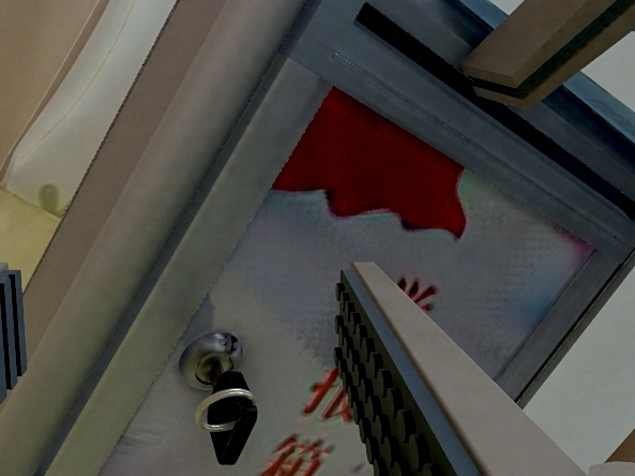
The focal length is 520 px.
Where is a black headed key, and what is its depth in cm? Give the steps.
Pixel: (231, 416)
Endpoints: (214, 450), (241, 372)
Size in pixels = √((241 − 214)² + (450 − 372)²) = 83 px
True size ≈ 2.3 cm
Depth = focal length × true size ÷ size in pixels = 520 × 2.3 ÷ 83 = 14.4 cm
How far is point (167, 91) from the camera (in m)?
0.170
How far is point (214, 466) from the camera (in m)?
0.192
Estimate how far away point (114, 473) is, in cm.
17.8
